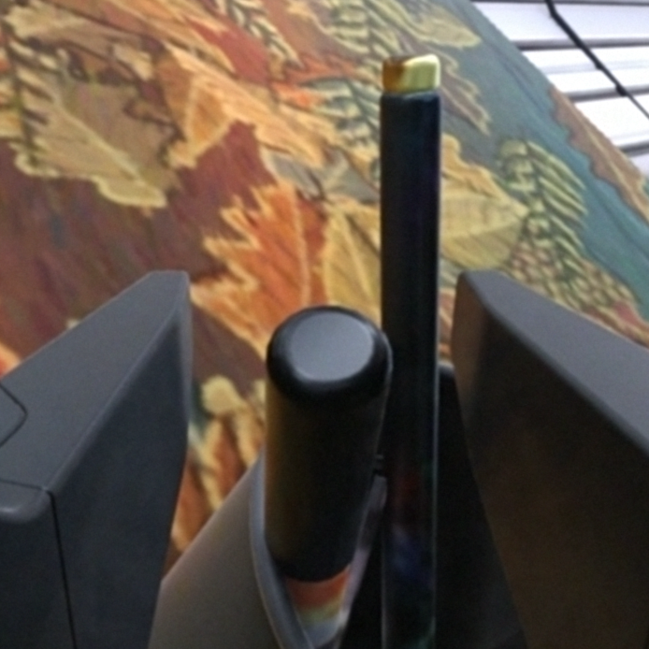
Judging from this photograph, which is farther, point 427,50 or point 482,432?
point 427,50

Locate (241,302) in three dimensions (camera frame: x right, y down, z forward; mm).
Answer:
(-25, -7, 288)

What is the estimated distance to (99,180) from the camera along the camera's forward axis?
29.1cm

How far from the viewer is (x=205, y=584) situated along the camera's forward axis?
0.510ft

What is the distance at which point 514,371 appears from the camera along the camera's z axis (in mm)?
89

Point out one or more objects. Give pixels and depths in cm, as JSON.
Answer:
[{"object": "black pen", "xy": [411, 139], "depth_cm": 15.1}, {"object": "marker", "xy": [316, 353], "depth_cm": 10.0}]

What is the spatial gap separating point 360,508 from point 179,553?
0.365ft

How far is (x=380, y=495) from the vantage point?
174mm

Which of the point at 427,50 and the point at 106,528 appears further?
the point at 427,50

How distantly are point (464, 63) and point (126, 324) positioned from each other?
1.362 ft

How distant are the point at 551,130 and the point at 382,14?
0.322 ft

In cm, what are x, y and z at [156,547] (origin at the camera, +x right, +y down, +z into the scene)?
(-1.6, 2.1, 9.0)

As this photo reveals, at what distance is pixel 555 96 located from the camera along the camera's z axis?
503 millimetres

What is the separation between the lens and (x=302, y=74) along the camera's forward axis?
391 millimetres

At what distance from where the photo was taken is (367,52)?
0.431 meters

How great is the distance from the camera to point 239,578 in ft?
0.471

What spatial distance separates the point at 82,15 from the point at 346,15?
0.473 ft

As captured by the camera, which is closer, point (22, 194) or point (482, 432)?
point (482, 432)
